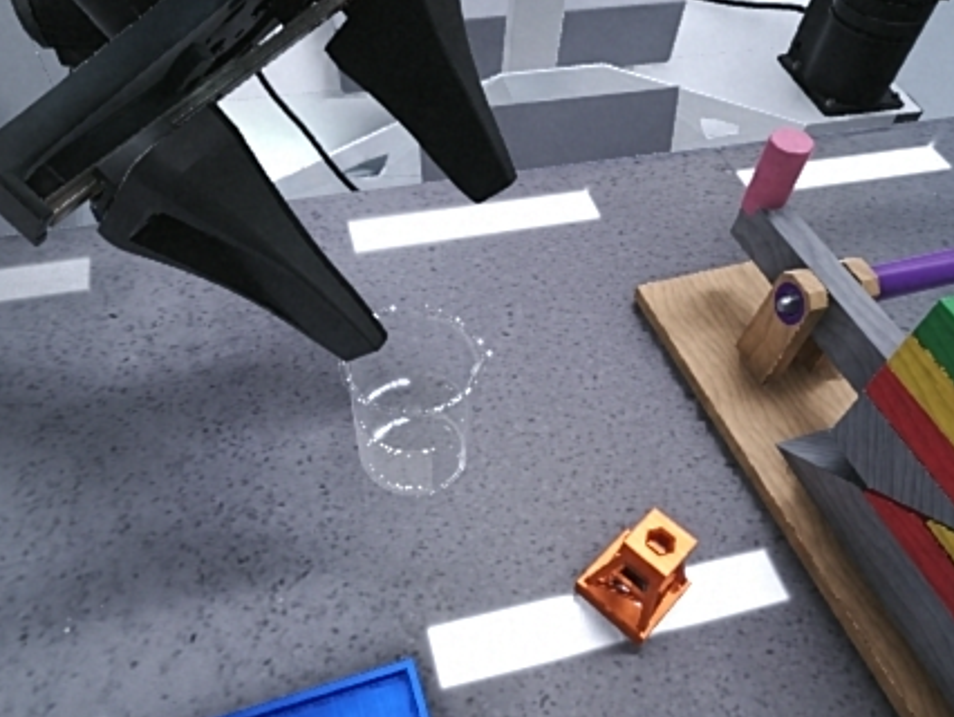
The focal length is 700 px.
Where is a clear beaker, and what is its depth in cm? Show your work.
Location: (408, 384)
Edges: (384, 488), (427, 307)
Size in the image = √((427 - 384)² + (488 - 307)²) = 186 px
Real size ≈ 6.9 cm
Depth = focal length · real size / size in the image = 700 · 6.9 / 186 = 26.0 cm
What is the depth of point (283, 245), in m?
0.17
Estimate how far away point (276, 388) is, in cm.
30.0
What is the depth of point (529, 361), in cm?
31.4
